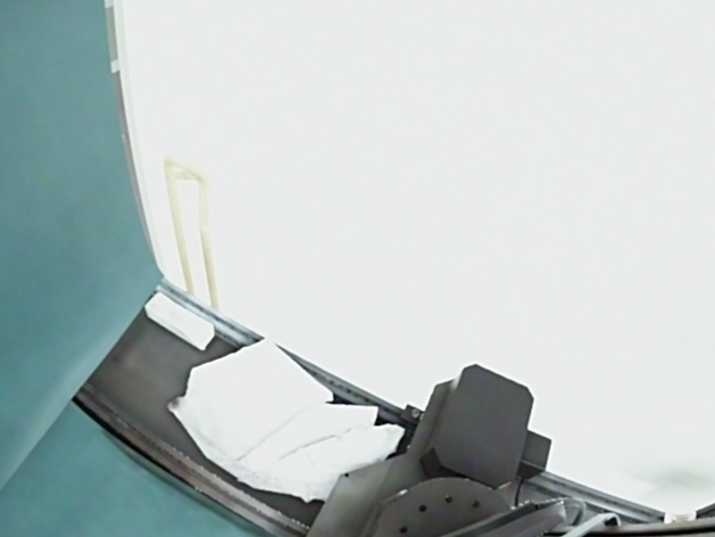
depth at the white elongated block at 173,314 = 18 in
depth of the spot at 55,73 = 10 in
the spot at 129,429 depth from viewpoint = 15 in
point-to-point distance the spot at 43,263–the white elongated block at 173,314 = 6 in
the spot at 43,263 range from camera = 13 in
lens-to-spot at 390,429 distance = 16 in
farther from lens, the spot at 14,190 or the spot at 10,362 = the spot at 10,362
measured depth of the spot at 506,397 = 15 in
